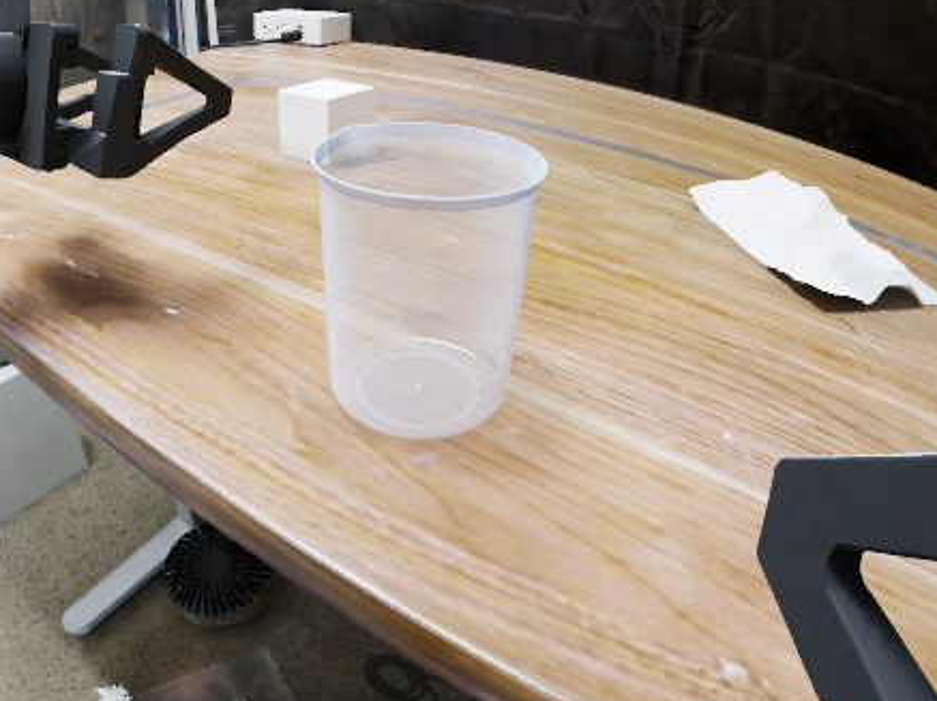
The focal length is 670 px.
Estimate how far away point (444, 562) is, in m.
0.20
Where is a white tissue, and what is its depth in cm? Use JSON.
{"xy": [817, 245], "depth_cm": 35.5}
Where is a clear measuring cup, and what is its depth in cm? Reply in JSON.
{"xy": [447, 234], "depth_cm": 18.5}
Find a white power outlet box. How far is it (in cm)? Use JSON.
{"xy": [292, 33], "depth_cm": 89.0}
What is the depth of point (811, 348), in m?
0.29
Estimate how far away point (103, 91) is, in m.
0.25
